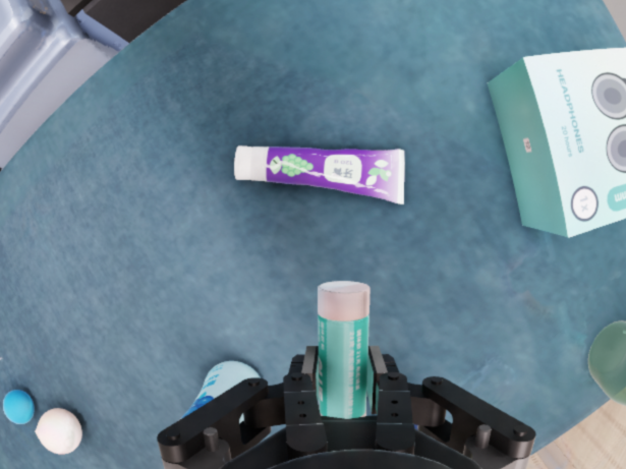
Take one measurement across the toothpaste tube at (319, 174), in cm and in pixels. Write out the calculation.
Physical size ≈ 16.4 cm
Edges: (234, 172), (404, 177)
Size in the image = √((404 - 234)² + (177 - 172)²) = 170 px
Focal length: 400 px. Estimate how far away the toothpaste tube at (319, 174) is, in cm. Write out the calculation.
Depth = focal length × physical size / size in the image = 400 × 16.4 / 170 = 38.6 cm
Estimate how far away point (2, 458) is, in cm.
47.2
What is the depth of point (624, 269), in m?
0.407
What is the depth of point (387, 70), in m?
0.369
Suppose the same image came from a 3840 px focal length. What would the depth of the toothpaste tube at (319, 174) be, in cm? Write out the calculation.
Depth = focal length × physical size / size in the image = 3840 × 16.4 / 170 = 370.4 cm
